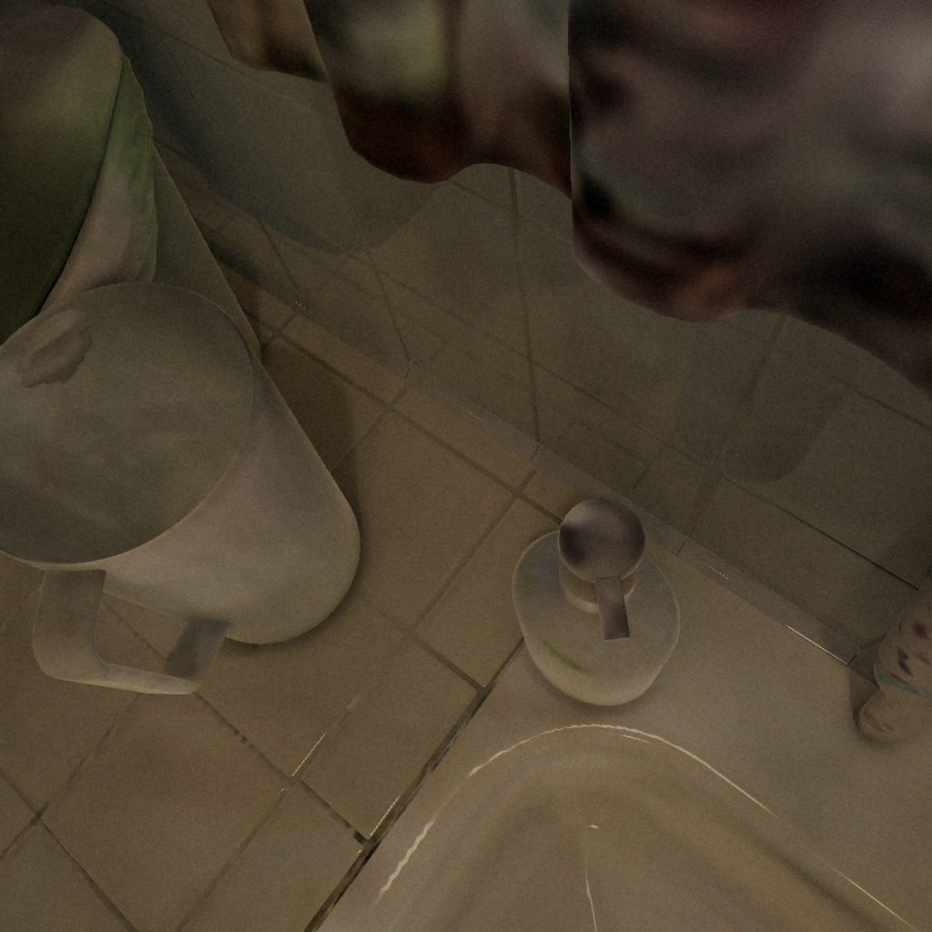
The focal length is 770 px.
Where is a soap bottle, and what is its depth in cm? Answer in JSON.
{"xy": [605, 622], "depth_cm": 26.7}
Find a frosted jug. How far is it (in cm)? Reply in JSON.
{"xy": [93, 505], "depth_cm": 41.4}
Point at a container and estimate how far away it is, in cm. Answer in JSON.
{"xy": [101, 249], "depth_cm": 35.3}
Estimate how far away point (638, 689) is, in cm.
39.6
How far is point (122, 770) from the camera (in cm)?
46.4
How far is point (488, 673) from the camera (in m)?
0.459
